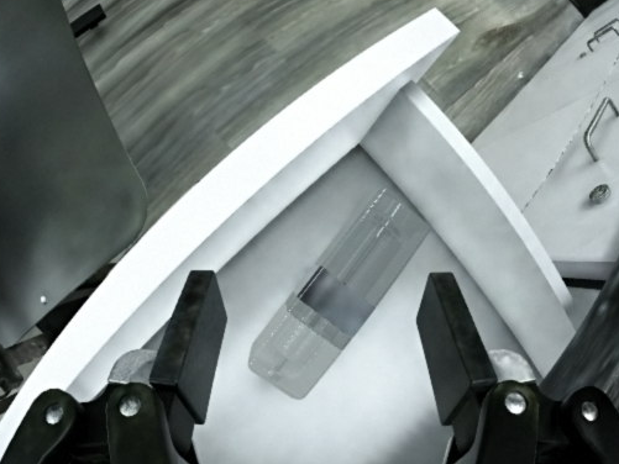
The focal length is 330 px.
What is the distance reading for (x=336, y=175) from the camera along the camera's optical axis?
26.5 centimetres

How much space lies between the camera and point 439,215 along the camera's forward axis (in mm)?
245

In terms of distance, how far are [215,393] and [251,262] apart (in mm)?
114

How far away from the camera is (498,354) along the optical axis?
64 millimetres

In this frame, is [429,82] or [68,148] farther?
[429,82]

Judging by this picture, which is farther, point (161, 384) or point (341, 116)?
point (341, 116)

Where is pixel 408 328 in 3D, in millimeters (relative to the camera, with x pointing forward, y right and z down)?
(263, 83, 81)

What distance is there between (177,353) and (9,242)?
0.237 metres

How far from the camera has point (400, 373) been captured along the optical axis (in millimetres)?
260

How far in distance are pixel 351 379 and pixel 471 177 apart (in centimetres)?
18.4

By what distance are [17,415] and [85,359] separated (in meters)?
0.068

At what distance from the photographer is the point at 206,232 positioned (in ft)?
0.401

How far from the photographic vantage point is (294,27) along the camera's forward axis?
0.994 m

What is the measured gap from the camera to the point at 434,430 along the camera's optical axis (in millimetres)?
259

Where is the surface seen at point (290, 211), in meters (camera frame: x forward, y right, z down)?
(0.260, -0.015, -0.016)

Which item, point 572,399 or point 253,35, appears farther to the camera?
point 253,35

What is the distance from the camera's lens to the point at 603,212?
0.188 m
